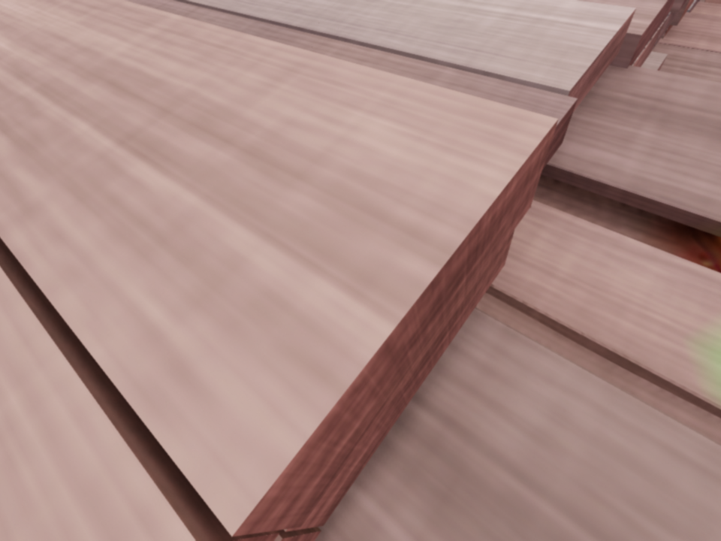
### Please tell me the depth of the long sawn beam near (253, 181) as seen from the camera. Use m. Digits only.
0.108

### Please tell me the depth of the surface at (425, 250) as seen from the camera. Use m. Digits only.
0.084

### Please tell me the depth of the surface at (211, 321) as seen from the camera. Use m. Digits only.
0.083

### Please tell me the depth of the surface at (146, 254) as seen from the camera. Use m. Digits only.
0.099

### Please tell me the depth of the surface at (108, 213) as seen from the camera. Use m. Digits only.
0.112

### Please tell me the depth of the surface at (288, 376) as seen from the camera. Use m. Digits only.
0.073

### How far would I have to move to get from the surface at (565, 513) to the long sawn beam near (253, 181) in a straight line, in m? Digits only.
0.146

